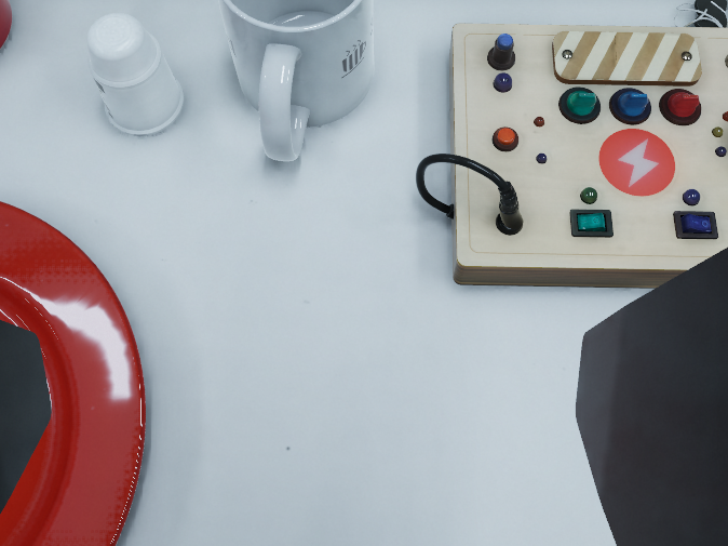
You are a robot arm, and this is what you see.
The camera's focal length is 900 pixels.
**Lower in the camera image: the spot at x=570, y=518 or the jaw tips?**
the spot at x=570, y=518

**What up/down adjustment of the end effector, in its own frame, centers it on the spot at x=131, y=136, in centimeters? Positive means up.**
-12.8

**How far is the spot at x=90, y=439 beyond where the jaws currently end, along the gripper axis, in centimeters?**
25.3

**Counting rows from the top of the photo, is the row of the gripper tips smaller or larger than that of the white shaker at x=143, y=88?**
larger

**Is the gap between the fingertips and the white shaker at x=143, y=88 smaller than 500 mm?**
yes

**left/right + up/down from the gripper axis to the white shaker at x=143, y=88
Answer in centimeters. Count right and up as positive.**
[-12.2, -9.1]

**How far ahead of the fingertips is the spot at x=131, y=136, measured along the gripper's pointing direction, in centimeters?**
39.5

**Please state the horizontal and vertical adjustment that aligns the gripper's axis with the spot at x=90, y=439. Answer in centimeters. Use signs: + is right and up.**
[-13.2, -22.6]

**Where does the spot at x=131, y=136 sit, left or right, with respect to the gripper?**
left

